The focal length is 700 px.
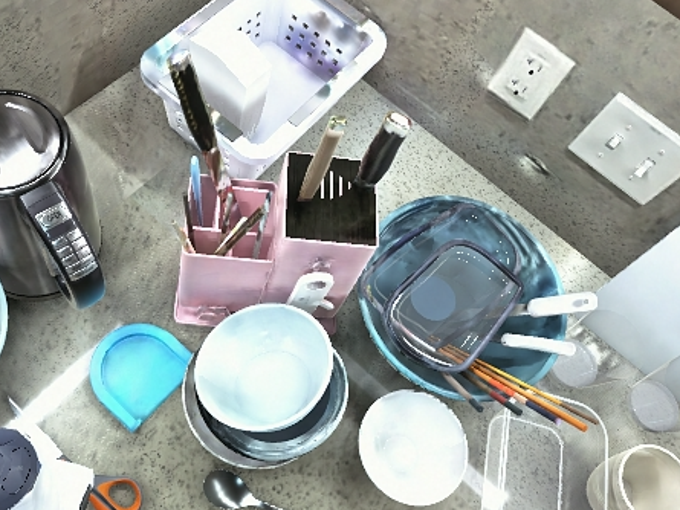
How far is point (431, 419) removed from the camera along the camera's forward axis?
85.3 centimetres

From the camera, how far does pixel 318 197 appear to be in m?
0.716

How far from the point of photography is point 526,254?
3.009 ft

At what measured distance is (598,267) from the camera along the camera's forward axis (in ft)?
3.426

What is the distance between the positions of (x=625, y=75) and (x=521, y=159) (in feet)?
0.696

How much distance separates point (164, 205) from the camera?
0.926 metres

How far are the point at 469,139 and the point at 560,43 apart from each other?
0.228 metres

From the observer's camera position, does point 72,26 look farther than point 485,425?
No

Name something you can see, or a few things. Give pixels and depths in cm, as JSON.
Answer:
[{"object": "white bowl", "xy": [420, 442], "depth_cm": 86.4}, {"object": "silver electric kettle", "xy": [29, 242], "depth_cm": 70.4}, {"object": "bright blue tray", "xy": [126, 359], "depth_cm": 82.9}, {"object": "light blue bowl", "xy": [277, 358], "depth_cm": 81.2}]

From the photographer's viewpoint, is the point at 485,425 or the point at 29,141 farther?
the point at 485,425

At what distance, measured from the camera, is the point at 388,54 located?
1.017m

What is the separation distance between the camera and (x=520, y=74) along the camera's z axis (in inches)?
35.18

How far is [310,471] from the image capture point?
2.725 ft

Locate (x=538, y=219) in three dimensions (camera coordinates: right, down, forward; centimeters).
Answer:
(29.2, -5.3, 105.4)

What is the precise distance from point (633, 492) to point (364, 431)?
361mm

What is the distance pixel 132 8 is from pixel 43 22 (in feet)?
0.486

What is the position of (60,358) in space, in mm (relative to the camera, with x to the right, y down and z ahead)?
(-331, 122, 814)
